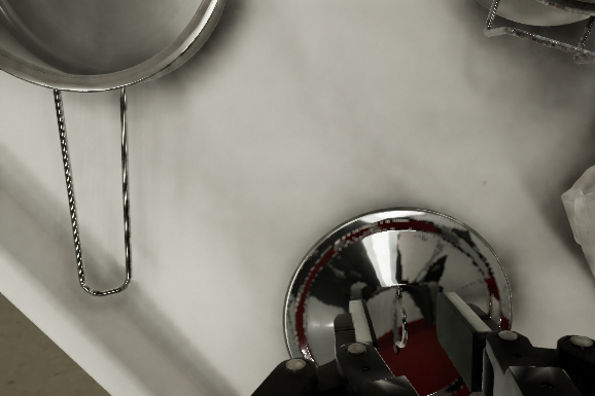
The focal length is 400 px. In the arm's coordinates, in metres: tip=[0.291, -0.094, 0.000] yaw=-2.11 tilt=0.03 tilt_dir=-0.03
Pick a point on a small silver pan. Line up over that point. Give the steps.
Small silver pan: at (60, 50)
Where the gripper would land: (397, 313)
Gap right in the picture ≈ -0.119 m
Gap up in the picture ≈ 0.111 m
Picture right, in the arm's axes = (cos(yaw), sin(yaw)) = (cos(-2.11), sin(-2.11)) = (-0.513, -0.858)
Picture up, in the arm's axes = (-sin(yaw), cos(yaw)) = (0.858, -0.513)
Move = gap right × picture right + gap up × picture up = -0.119 × (-0.513, -0.858) + 0.111 × (0.858, -0.513) = (0.156, 0.045) m
Target = tip + move = (0.291, -0.094) + (0.156, 0.045) = (0.447, -0.049) m
Distance to move = √(0.156² + 0.045²) = 0.162 m
Lined up already (within 0.02 m)? 0.162 ≥ 0.02, so no
